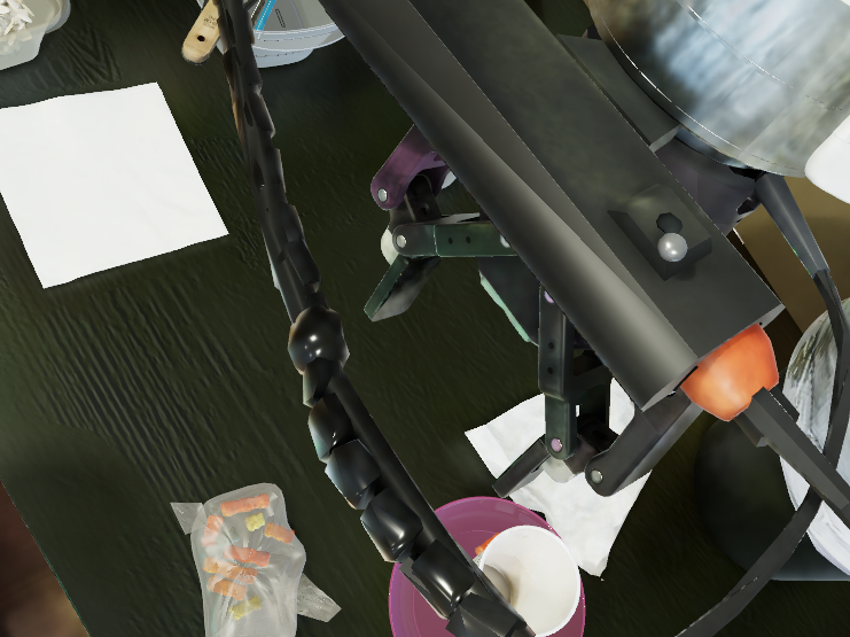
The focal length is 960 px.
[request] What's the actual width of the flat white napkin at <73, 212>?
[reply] Roughly 16.5 centimetres.
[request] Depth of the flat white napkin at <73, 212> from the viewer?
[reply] Roughly 83.6 centimetres.
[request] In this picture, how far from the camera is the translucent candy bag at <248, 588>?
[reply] Roughly 76.2 centimetres.
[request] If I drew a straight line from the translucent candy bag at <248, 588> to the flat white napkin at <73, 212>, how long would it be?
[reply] Roughly 36.3 centimetres.
